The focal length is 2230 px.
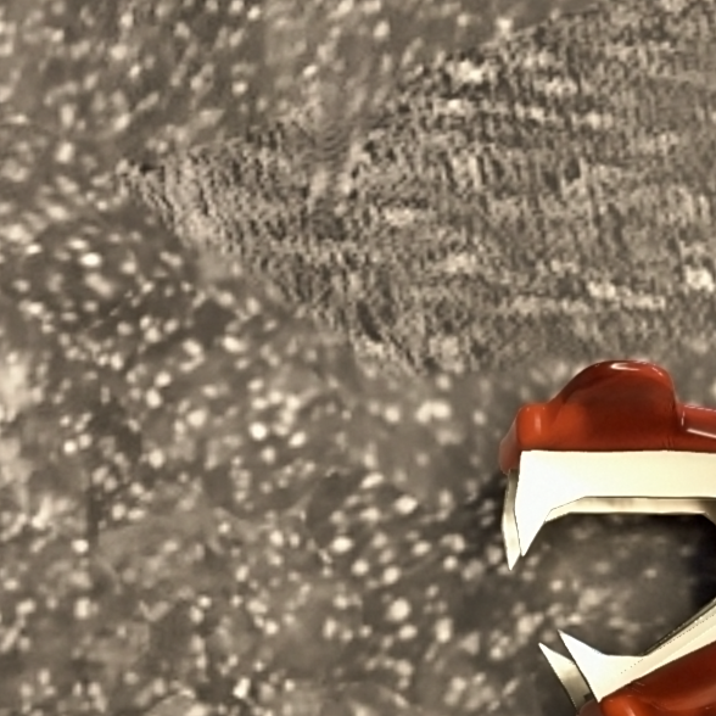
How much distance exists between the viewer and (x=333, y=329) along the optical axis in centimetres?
31.6

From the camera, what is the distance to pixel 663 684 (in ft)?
0.883

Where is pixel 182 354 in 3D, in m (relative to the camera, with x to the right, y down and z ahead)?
(-0.025, 0.000, 0.319)

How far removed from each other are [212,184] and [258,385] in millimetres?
31

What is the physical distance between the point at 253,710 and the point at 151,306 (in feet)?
0.197

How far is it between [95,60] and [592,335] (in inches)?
3.35

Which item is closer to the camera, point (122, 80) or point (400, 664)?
point (400, 664)

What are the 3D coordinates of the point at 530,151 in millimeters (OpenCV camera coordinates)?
(24, -29, 317)

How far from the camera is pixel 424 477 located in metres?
0.309

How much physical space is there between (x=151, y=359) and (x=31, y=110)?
4.3cm

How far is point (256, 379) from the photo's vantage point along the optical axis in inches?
12.46

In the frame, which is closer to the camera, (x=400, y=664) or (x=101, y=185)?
(x=400, y=664)

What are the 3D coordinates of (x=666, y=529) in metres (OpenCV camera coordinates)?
(0.042, 0.023, 0.302)

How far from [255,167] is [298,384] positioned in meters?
0.033

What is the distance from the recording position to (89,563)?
0.315m

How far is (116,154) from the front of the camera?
12.89 inches

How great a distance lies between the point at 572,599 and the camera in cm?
30.2

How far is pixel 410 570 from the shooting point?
30.7cm

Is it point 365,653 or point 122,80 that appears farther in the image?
point 122,80

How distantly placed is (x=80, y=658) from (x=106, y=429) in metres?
0.033

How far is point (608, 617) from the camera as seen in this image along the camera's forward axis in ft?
0.988
